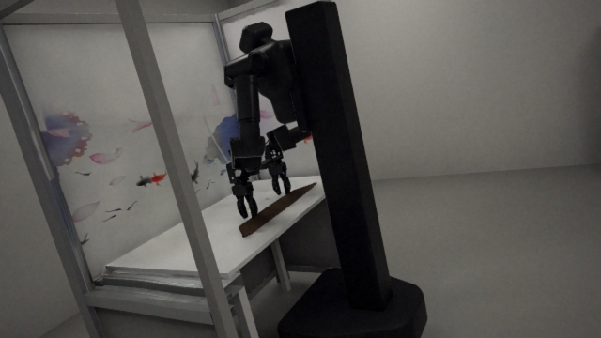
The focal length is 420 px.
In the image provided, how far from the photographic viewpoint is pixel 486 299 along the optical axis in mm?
2172

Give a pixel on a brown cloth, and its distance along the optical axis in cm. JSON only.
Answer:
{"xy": [248, 226], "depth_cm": 181.1}

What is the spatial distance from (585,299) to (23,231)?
338.5 cm

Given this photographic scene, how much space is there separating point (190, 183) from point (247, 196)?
2.191 ft

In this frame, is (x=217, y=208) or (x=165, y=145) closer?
(x=165, y=145)

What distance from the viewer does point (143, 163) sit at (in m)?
1.997

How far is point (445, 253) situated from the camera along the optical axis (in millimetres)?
2742

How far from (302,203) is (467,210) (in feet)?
6.162

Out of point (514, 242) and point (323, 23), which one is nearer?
point (323, 23)

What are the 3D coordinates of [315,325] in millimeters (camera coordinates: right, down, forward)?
(67, 679, 1815)

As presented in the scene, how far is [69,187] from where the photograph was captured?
66.10 inches

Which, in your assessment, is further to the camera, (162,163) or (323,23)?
(162,163)

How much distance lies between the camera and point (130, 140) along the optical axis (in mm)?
1943

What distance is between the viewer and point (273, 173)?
2.118m

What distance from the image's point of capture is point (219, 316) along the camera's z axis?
1.292m

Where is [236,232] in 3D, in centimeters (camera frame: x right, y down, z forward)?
(-27.8, 27.4, 180.4)

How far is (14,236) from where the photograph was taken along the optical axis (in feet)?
9.255

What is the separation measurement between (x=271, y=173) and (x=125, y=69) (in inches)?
33.30
